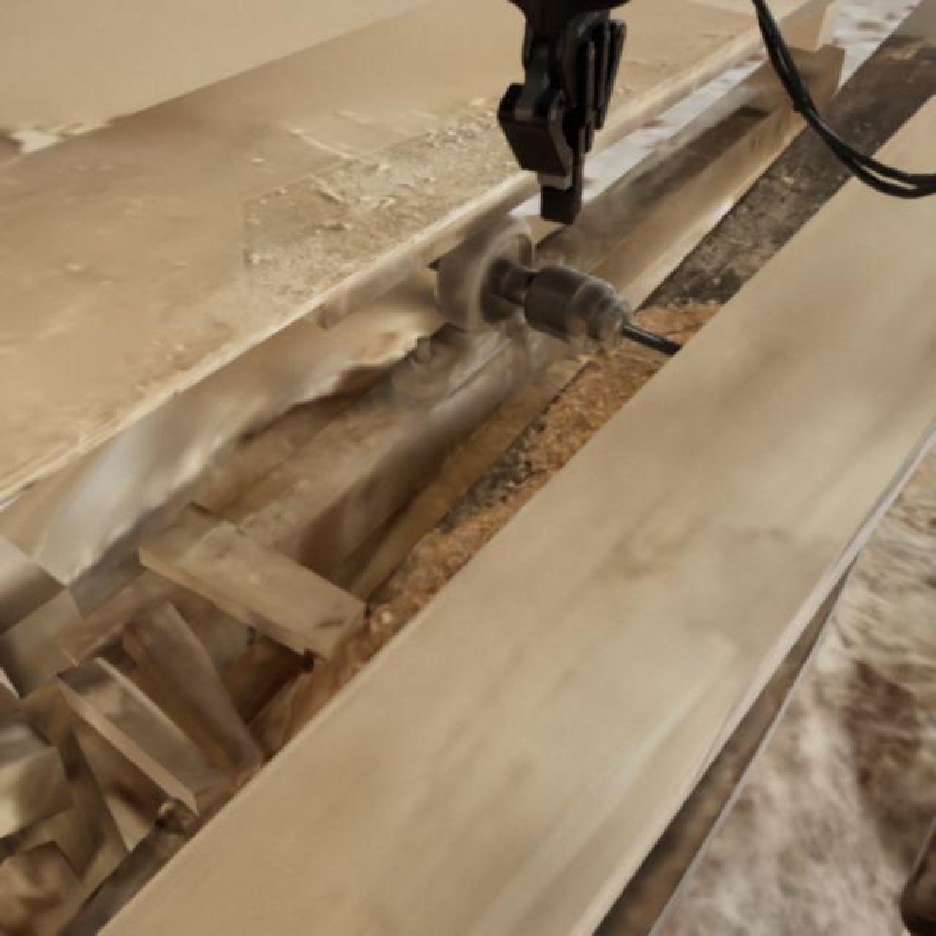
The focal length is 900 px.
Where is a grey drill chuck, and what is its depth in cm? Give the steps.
Position in the image: (578, 300)
Opposite edges: (569, 344), (596, 277)
Size in pixels = √((596 − 569)² + (344 − 277)²) = 72 px
Physical size ≈ 5.3 cm
Distance = focal length × physical size / size in pixels = 900 × 5.3 / 72 = 66.2 cm
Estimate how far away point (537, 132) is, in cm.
44.0
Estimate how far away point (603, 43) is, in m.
0.465
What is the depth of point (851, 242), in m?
0.659
